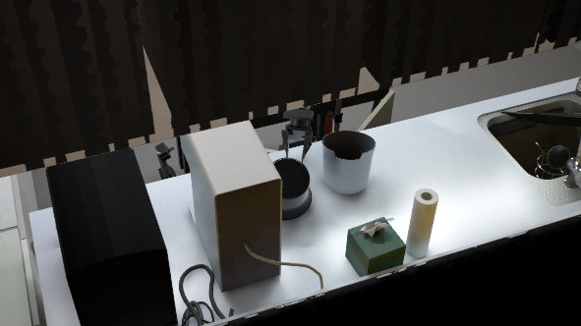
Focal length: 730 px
Q1. What depth would a depth sensor at the camera report for the green tissue box located at 376,256, in m? Tell me briefly.
A1. Depth: 1.94 m.

Q2. Find the real distance, not the image one, between the green tissue box located at 376,256 and the white paper towel roll located at 424,230. Use m. Tell me briefly.
A2. Looks like 0.17 m.

Q3. How far does the point at 417,286 lie from the point of view of this shot, in m? Tell me briefly.
A3. Somewhere near 2.09 m.

Q4. How far back from the lens is the white paper towel roll located at 424,230, in m? Tell me briefly.
A4. About 2.01 m.

Q5. What is the Euclidean distance between the black coffee machine located at 125,221 and the point at 417,286, in m? Tell me briefly.
A5. Somewhere around 0.86 m.

